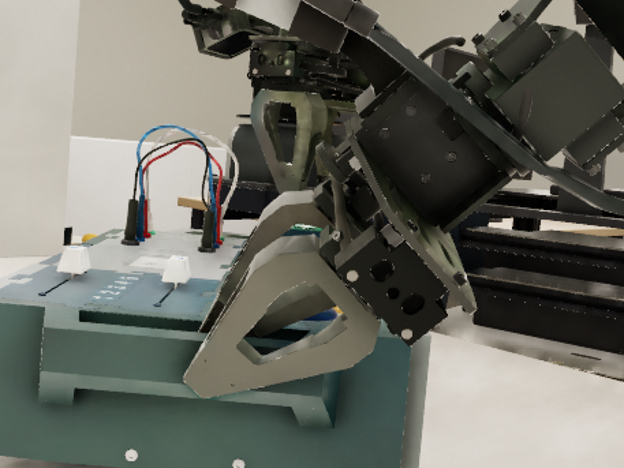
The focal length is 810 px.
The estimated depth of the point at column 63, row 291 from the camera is 40.8 cm.
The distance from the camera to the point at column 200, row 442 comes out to 37.8 cm.
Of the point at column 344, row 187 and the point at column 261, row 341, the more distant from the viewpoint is the point at column 344, row 187.
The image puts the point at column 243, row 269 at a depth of 34.7 cm.
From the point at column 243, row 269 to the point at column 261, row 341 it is 3.2 cm.
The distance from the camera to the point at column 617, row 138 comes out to 27.9 cm.
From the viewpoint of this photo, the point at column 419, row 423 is 39.0 cm away.
